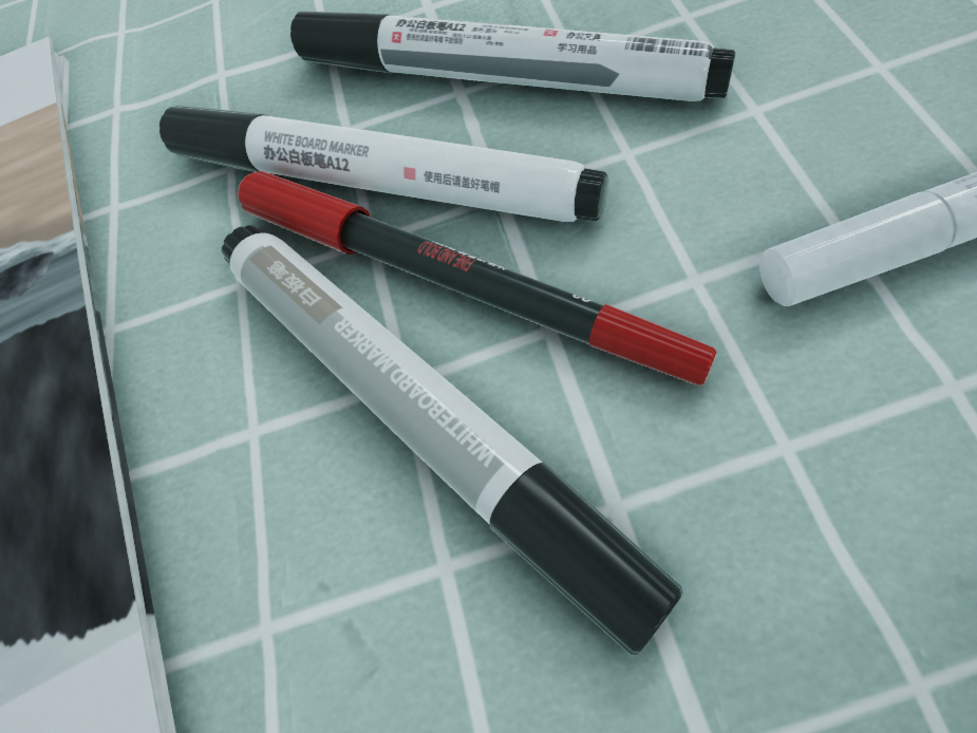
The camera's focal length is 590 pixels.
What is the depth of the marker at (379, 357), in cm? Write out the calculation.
Real size ≈ 1.6 cm
Edges: (349, 389), (398, 339)
Size in the image = √((398 - 349)² + (389 - 339)²) = 70 px
Distance = focal length × real size / size in the image = 590 × 1.6 / 70 = 13.5 cm
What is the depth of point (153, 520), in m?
0.14
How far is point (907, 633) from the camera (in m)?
0.11
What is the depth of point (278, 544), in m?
0.13
